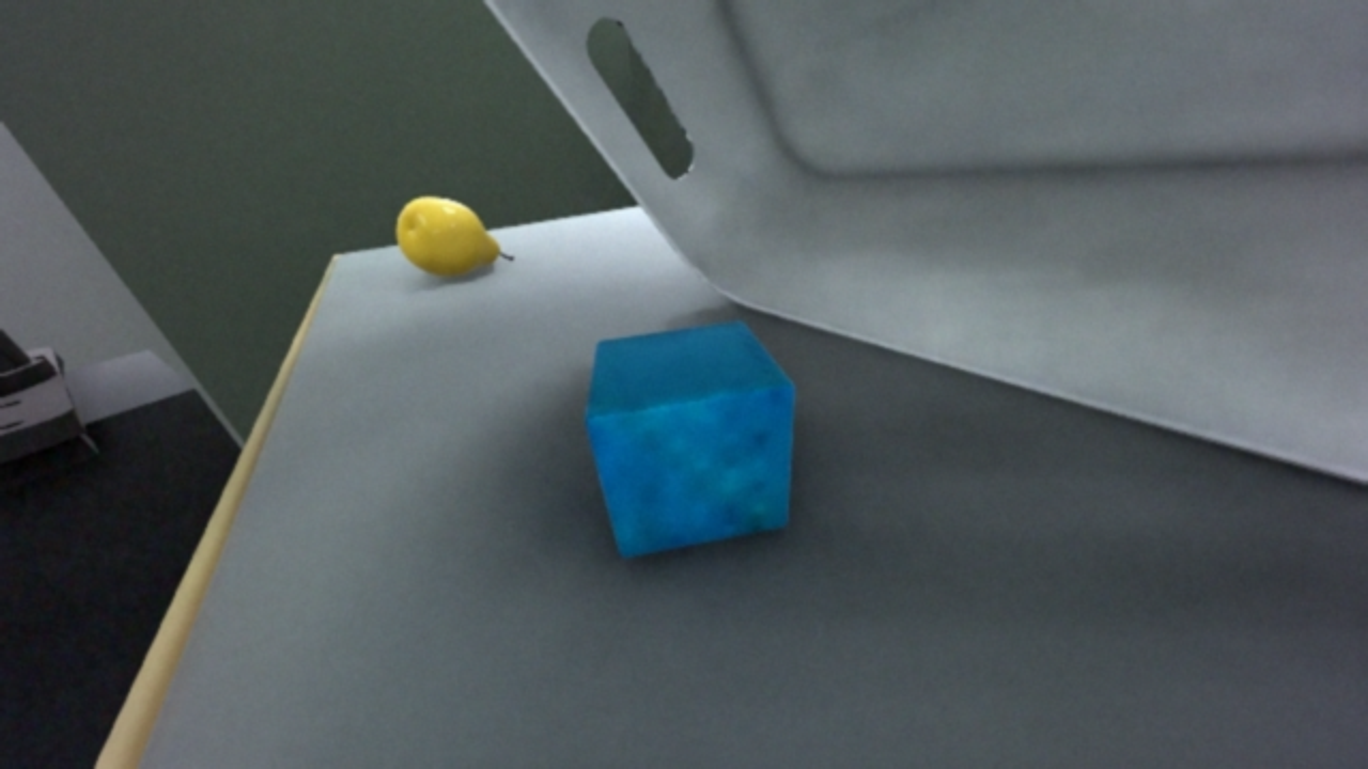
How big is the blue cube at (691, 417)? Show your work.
Physical span ≈ 5.2 cm
Edge pixels: (679, 329), (709, 541)
Span in pixels = sqrt((709 - 679)^2 + (541 - 329)^2) = 214 px
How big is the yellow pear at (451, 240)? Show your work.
Physical span ≈ 7.0 cm
Edge pixels: (423, 269), (476, 215)
Span in pixels = sqrt((476 - 423)^2 + (269 - 215)^2) = 76 px
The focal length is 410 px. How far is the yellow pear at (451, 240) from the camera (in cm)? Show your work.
Depth = focal length * physical span / span in pixels = 410 * 7.0 / 76 = 37.8 cm
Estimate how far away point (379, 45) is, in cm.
84.6
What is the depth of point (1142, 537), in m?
0.09
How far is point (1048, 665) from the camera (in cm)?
6.7
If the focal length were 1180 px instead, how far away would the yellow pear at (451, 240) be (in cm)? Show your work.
Depth = focal length * physical span / span in pixels = 1180 * 7.0 / 76 = 108.7 cm
